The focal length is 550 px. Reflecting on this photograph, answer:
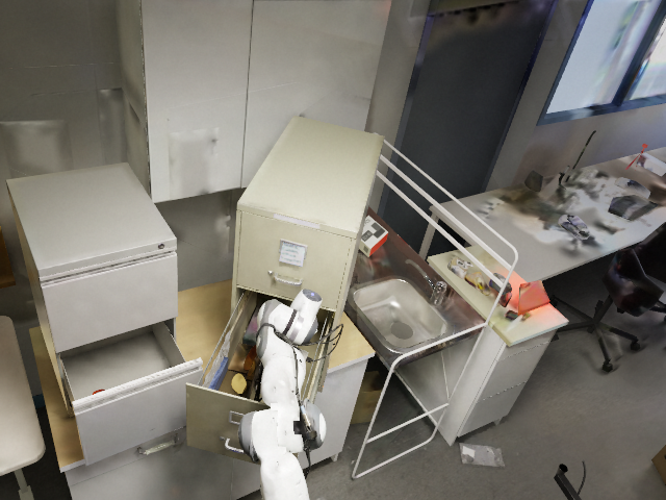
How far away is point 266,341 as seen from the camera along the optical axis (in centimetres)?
149.9

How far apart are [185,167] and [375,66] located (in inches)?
35.53

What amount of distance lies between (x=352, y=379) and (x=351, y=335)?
0.665 feet

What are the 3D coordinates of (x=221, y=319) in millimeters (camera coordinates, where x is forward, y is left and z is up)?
(2336, 478, -296)

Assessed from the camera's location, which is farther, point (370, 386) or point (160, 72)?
point (370, 386)

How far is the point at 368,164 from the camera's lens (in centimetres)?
200.2

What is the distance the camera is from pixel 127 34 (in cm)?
187.9

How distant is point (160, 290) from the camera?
5.663ft

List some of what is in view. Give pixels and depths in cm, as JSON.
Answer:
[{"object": "clear bag", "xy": [486, 454], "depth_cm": 306.9}, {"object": "wall cupboard door", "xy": [211, 58], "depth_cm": 190.5}]

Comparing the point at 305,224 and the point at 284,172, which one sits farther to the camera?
the point at 284,172

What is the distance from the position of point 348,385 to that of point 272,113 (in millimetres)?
1216

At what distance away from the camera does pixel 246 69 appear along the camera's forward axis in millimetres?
2001

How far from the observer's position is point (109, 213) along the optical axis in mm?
1681

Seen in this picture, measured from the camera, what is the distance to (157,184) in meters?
2.089

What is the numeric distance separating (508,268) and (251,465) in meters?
1.408

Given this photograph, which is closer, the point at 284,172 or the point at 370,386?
the point at 284,172

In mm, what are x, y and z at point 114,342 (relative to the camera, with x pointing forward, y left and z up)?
(2072, 826, -349)

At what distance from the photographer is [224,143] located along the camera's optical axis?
2.140 m
